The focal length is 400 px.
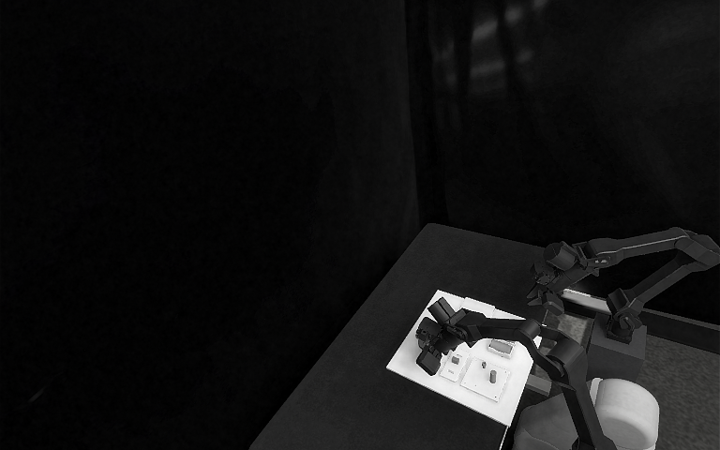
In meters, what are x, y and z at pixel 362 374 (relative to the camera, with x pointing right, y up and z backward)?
(0.007, -0.473, -1.252)

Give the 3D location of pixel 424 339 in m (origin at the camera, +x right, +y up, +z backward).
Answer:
(0.181, -0.324, -1.116)

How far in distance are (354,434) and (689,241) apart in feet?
3.299

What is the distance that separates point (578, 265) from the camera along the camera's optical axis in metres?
1.086

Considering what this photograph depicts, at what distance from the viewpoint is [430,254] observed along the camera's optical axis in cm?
168.5

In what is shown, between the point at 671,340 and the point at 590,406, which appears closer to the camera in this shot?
the point at 590,406

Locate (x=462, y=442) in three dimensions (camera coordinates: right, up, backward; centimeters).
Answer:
(27.0, -57.1, -104.1)

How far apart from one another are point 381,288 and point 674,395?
1.497 meters

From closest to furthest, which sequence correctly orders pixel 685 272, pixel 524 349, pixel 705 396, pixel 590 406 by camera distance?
1. pixel 590 406
2. pixel 685 272
3. pixel 524 349
4. pixel 705 396

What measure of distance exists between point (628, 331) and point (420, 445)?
2.345 feet

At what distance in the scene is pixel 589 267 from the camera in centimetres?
108.5

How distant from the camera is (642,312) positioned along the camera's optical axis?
2201 millimetres

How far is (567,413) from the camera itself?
1.155m

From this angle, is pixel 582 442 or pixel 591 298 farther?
pixel 591 298

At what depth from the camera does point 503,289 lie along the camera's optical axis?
146.4 cm

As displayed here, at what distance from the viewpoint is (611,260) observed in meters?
1.048

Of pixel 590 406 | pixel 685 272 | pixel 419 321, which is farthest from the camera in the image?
pixel 419 321

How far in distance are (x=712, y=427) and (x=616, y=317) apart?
1101mm

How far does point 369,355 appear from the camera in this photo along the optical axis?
1.306 m

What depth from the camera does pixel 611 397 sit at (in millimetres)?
1070

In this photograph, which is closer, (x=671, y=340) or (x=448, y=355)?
(x=448, y=355)

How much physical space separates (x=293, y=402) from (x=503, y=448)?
1090 mm

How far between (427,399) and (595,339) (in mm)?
569
